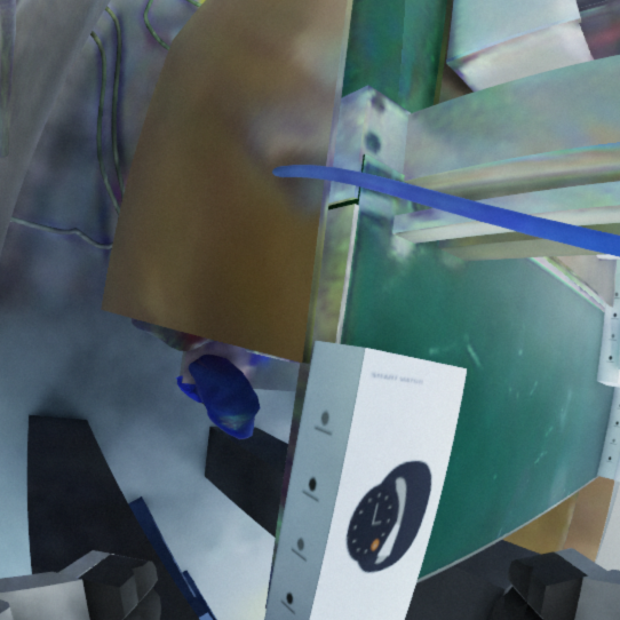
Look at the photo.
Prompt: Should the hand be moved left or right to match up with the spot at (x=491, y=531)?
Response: Right.

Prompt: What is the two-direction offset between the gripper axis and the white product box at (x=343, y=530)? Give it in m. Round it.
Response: Right by 0.01 m and down by 0.02 m.

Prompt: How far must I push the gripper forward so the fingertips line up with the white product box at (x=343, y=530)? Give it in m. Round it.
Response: ~0.09 m.

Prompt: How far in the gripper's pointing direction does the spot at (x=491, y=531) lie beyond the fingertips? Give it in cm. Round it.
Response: ~28 cm.

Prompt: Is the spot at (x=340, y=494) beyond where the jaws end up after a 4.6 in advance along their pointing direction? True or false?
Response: False.

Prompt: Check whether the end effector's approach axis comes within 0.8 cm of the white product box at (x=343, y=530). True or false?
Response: False.

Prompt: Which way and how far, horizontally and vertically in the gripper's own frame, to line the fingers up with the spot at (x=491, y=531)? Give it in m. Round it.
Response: Right by 0.15 m and down by 0.10 m.

